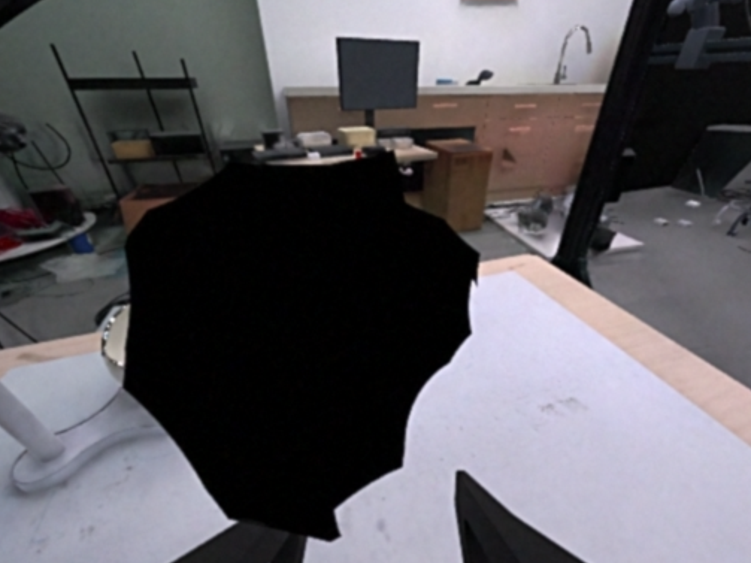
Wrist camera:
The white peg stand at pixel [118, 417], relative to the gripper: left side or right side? left
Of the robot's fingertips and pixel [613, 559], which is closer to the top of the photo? the robot's fingertips
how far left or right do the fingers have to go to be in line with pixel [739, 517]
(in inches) 11.9 inches to the right
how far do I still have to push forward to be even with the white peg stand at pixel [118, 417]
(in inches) approximately 8.8 inches
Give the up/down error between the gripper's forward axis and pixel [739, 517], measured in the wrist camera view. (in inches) 6.1 inches down
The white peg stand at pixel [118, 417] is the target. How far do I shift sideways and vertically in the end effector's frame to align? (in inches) 11.4 inches to the left, 4.4 inches down
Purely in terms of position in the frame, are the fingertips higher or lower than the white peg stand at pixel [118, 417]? lower
